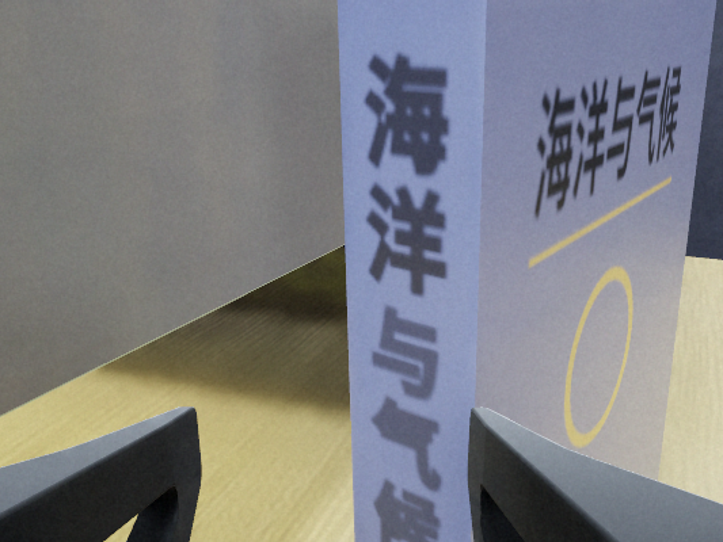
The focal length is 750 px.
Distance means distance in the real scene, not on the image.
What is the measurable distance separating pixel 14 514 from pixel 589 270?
0.166 meters

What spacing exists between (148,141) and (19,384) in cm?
6.1

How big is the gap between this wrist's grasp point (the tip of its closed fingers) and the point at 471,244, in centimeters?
4.8

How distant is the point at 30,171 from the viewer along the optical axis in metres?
0.150

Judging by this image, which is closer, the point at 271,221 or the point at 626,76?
the point at 626,76

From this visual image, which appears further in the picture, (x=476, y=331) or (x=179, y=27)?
(x=179, y=27)

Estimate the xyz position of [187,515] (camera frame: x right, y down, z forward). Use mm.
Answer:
(-28, 39, 119)

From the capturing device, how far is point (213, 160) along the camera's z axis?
19.6cm

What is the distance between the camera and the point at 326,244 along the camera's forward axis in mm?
251

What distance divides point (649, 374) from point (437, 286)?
6.07 inches

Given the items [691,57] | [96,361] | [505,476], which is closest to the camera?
[505,476]

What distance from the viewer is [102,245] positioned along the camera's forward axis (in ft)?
0.553

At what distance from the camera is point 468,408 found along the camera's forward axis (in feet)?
0.524

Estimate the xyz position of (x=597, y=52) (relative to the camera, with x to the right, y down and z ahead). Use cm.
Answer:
(5.7, -5.3, 17.9)

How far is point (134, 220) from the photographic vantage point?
0.176 m

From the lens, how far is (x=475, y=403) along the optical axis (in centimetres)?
15.9

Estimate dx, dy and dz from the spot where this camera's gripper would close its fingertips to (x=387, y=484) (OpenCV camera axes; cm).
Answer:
(1.1, 2.3, 5.4)

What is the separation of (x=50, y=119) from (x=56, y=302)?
0.038 meters

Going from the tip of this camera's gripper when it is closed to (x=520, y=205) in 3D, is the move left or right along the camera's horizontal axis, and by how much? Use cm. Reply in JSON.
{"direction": "right", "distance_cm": 3.9}

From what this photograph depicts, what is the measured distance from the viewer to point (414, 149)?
0.491ft

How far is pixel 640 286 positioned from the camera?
0.245 m

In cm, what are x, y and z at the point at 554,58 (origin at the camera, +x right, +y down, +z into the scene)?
(4.2, -4.6, 16.0)

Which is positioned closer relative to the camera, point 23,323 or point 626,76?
point 23,323

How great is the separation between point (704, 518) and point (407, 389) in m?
0.107

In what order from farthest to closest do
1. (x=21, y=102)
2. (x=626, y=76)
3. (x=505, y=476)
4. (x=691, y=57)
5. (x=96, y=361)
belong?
(x=691, y=57) > (x=626, y=76) > (x=96, y=361) > (x=21, y=102) > (x=505, y=476)

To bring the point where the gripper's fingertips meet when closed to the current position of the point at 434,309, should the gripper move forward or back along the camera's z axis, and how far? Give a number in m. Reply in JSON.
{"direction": "forward", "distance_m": 0.031}

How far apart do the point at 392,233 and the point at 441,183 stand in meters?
0.017
